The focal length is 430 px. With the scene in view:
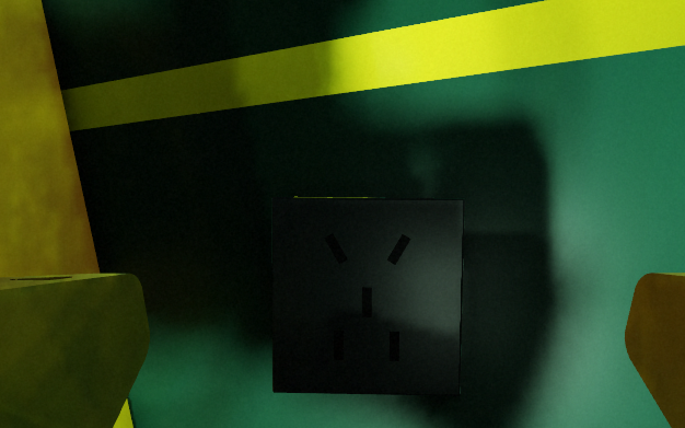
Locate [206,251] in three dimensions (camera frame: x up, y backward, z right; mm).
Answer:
(-11, -126, -40)

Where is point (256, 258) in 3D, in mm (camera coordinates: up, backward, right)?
(-13, -126, -25)

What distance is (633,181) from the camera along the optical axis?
0.12m

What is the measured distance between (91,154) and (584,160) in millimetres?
141

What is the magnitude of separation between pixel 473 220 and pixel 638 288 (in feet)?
0.19

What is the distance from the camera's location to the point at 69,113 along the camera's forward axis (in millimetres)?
126

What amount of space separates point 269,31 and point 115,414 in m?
0.10

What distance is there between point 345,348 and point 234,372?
0.158ft

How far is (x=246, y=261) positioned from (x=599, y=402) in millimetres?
111

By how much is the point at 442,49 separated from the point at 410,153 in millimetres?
30

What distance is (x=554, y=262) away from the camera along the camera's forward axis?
122 millimetres

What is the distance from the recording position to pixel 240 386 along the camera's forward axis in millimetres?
128

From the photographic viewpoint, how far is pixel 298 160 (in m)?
0.12

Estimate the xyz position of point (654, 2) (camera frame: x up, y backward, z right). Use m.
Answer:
(0.058, -0.117, 0.086)

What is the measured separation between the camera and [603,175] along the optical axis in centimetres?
12.0

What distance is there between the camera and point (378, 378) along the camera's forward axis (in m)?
0.10

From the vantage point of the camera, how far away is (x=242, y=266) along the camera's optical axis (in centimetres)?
12.6

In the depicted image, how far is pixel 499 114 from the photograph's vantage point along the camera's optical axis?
121 mm
